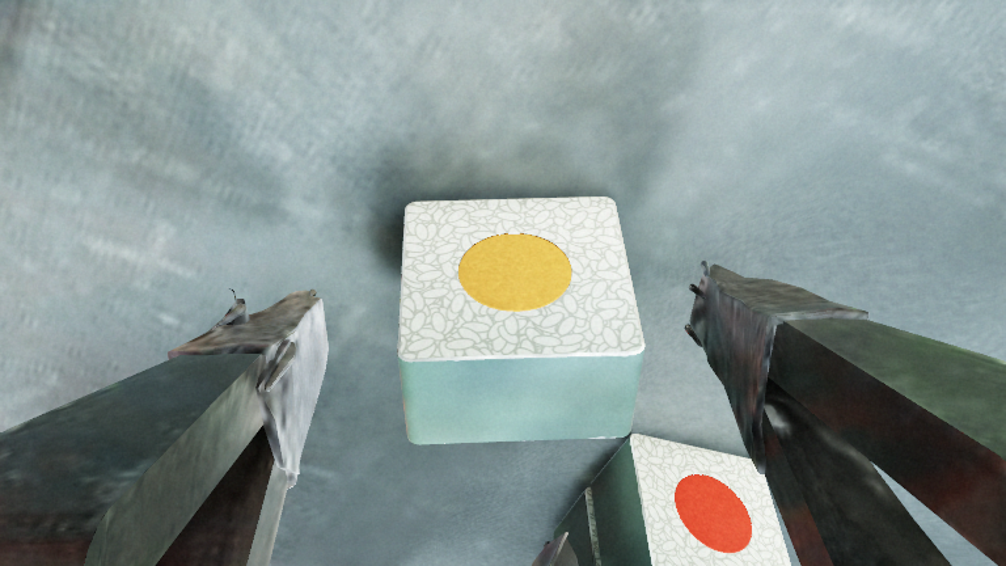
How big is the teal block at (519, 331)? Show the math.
Physical size ≈ 4.2 cm
Endpoints: (516, 199), (523, 440)
Size in pixels = √((523 - 516)² + (440 - 199)²) = 241 px
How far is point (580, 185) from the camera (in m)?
0.159
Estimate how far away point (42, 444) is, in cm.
8.9
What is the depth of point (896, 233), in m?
0.170
